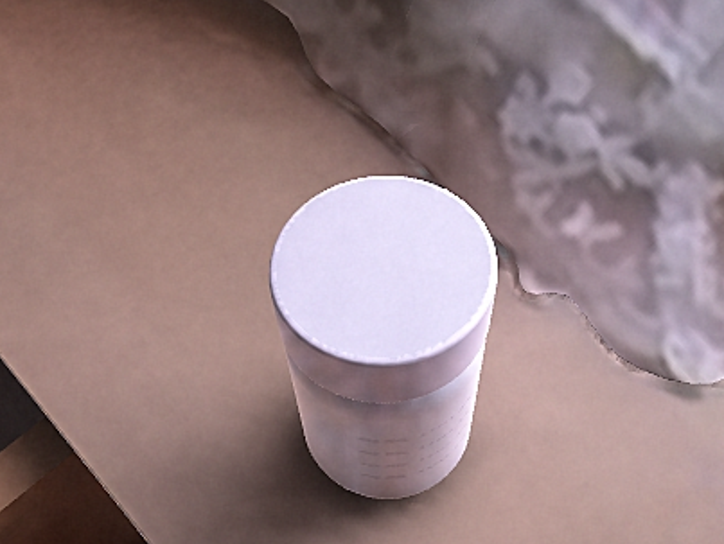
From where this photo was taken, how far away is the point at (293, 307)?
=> 18.5 cm
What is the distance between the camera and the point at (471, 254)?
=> 19.0 cm
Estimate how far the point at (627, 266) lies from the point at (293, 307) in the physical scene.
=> 12.7 cm
